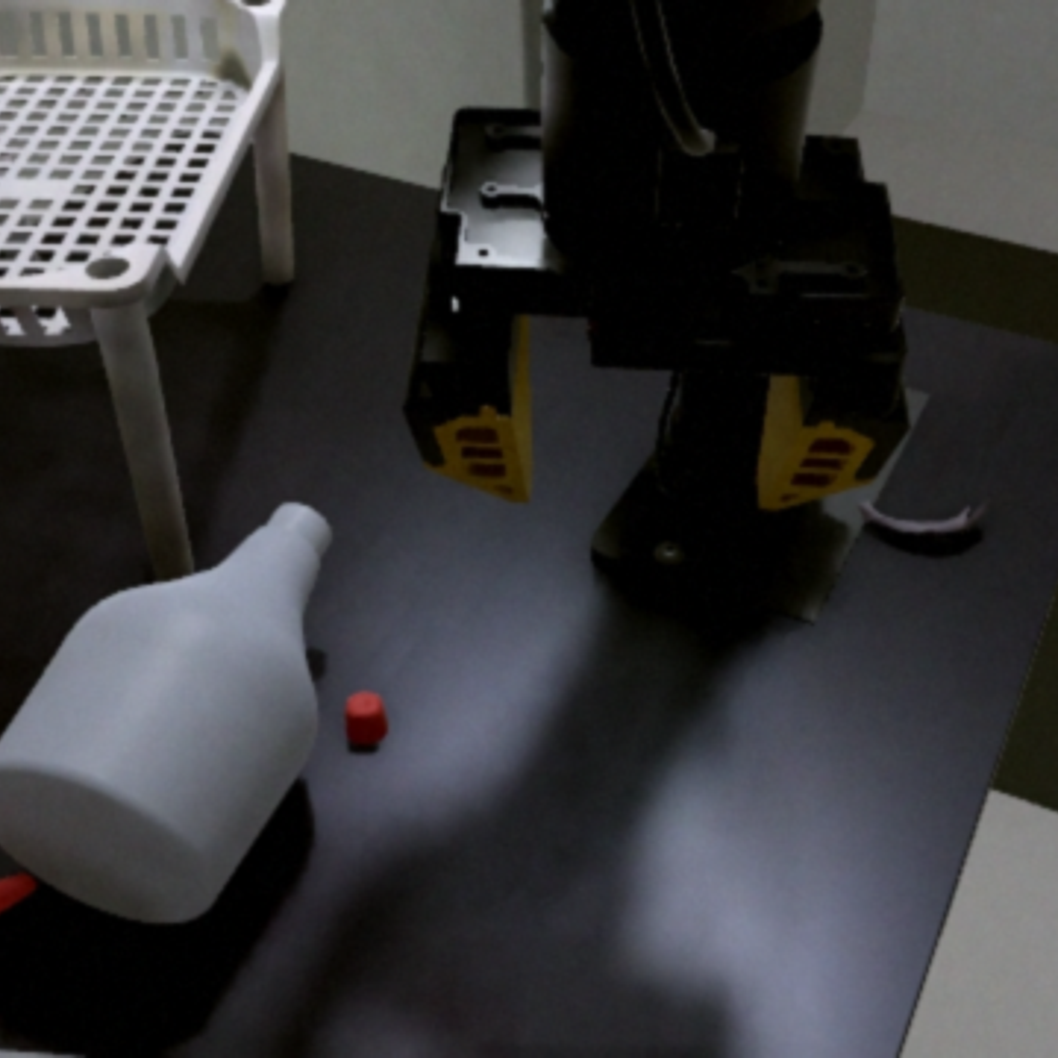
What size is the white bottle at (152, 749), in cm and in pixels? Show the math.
Real span ~ 16.2 cm
Edge pixels: (60, 889), (314, 508)
Span in the image = sqrt((314 - 60)**2 + (889 - 508)**2) = 458 px
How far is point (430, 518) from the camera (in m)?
0.639
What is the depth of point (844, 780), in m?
0.532
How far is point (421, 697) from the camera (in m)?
0.558
